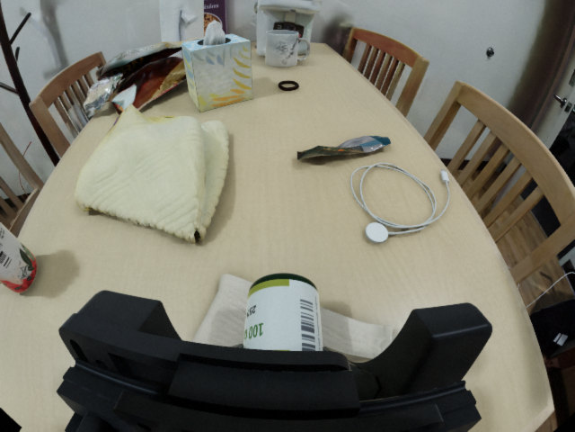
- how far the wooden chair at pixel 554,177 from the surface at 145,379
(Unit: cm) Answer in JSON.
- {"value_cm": 58}
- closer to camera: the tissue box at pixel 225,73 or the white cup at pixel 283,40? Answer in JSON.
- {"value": "tissue box"}
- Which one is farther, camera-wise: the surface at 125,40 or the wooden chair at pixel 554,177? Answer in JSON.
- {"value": "surface at 125,40"}
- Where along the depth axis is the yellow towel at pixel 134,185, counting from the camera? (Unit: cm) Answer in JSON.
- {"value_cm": 27}
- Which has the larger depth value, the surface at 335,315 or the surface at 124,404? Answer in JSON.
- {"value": "surface at 335,315"}
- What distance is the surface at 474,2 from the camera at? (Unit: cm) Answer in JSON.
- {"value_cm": 69}
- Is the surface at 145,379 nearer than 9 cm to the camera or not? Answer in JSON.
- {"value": true}
